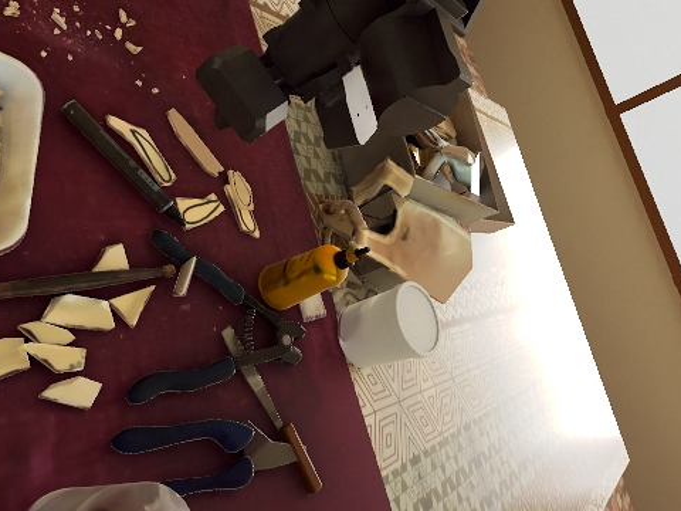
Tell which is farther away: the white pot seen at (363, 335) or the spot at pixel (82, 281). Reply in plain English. The white pot seen at (363, 335).
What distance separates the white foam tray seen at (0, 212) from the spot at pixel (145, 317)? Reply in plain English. Close to 126 mm.
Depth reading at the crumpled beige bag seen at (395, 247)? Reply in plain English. I'd say 597 mm.
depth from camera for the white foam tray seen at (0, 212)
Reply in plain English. Maybe 334 mm.
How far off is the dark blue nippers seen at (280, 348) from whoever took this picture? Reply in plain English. Looks like 470 mm.
